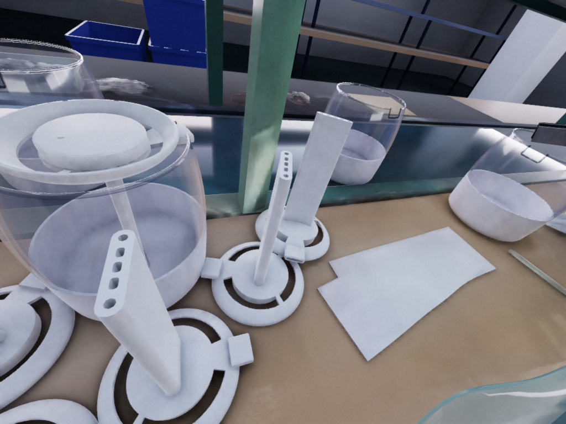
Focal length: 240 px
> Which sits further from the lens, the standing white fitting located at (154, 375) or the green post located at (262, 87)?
The green post.
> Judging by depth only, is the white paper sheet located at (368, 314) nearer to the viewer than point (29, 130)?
No.
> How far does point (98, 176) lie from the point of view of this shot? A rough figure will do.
About 0.14 metres.
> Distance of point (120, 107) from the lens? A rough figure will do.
About 0.22 metres.
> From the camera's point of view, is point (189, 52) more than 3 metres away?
No.
